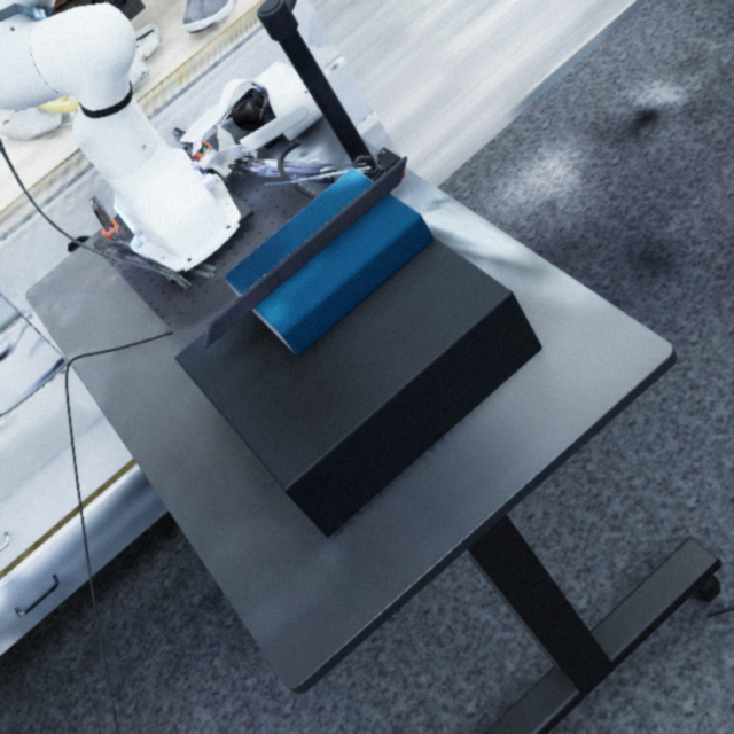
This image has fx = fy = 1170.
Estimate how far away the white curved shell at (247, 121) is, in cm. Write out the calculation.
Physical span ≈ 11.9 cm
Opposite edges: (225, 86), (262, 145)
Apparent span = sqrt((262 - 225)^2 + (145 - 86)^2) = 70 px
Distance = focal length * physical span / apparent span = 1170 * 11.9 / 70 = 198.9 cm
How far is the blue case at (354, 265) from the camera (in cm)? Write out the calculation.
Physical span ≈ 23.3 cm
Opposite edges: (275, 333), (417, 212)
Apparent span = sqrt((417 - 275)^2 + (333 - 212)^2) = 187 px
Distance = focal length * physical span / apparent span = 1170 * 23.3 / 187 = 145.8 cm
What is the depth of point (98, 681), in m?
2.466
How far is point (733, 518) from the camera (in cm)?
202.9
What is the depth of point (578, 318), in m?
1.447
